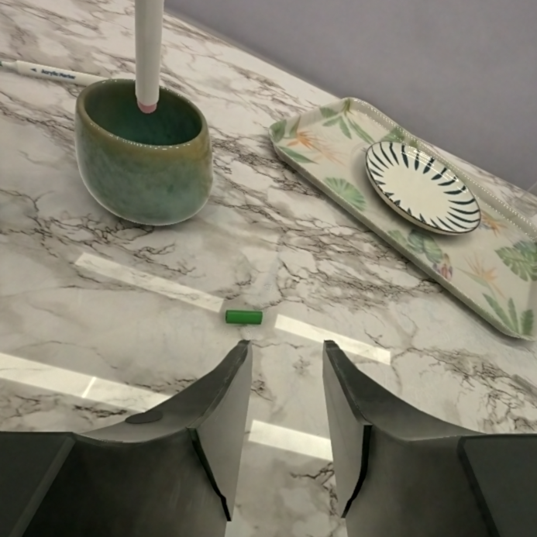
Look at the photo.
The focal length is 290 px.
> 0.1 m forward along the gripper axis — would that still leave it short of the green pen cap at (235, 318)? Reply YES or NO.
NO
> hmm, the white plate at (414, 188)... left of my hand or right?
Right
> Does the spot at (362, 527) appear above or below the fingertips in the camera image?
Below
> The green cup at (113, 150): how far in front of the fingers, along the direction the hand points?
0.138 m
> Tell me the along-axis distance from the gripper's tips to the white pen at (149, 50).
0.117 m
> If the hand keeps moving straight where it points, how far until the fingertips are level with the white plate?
0.358 m
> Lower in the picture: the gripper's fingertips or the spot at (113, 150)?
The gripper's fingertips
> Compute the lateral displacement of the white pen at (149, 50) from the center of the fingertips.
Left by 0.072 m
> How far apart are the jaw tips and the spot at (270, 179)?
0.294 m
